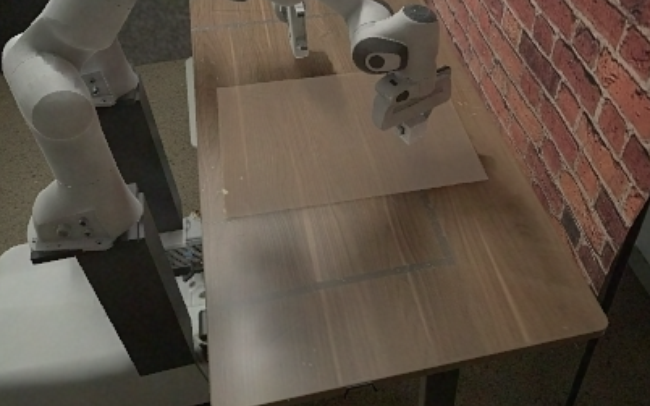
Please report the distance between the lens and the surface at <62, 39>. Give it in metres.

1.12 m

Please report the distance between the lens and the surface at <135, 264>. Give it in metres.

1.42 m

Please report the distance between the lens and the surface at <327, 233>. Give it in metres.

1.34 m

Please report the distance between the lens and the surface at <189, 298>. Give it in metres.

1.91 m

